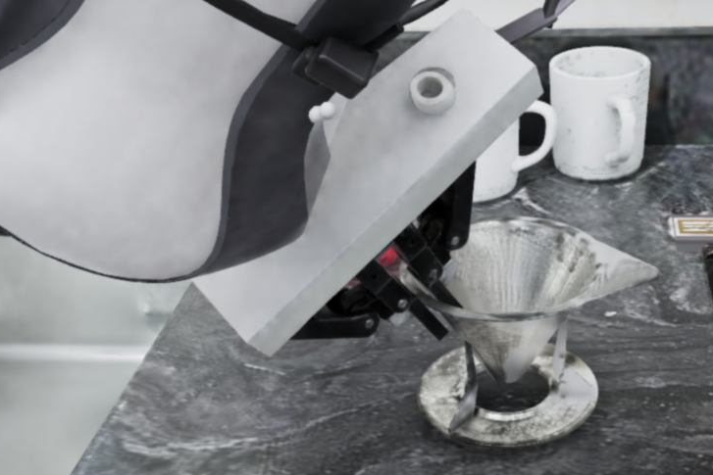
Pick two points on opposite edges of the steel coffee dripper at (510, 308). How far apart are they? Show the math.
Actual size ≈ 13.1 cm
Edge pixels: (447, 435), (554, 221)
Apparent size = √((554 - 447)² + (435 - 221)²) = 239 px
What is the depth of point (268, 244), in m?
0.244
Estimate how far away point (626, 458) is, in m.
0.552
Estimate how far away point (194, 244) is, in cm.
23.1
